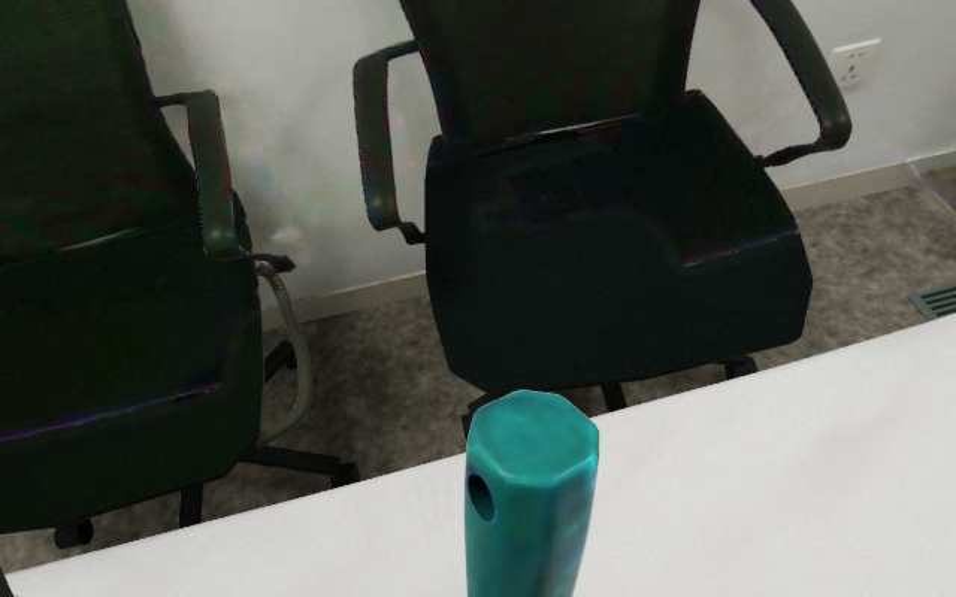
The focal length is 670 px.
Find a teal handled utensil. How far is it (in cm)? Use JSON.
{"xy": [537, 445], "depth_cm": 11.3}
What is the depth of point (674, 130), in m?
1.13
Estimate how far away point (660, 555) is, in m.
0.46
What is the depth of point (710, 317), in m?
0.89
